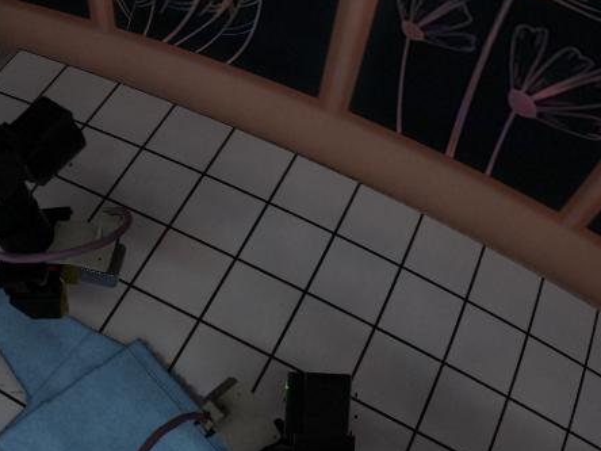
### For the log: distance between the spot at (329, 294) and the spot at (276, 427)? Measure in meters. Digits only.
0.249

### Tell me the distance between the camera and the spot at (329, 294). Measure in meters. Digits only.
0.832

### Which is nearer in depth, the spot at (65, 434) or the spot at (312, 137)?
spot at (65, 434)

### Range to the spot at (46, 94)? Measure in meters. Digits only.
0.948

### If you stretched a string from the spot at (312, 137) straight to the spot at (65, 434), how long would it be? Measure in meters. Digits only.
0.523

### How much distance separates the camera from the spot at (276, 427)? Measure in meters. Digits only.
0.616

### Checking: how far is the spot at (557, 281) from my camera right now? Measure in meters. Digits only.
0.930

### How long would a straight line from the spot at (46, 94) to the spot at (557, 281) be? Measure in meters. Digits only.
0.826

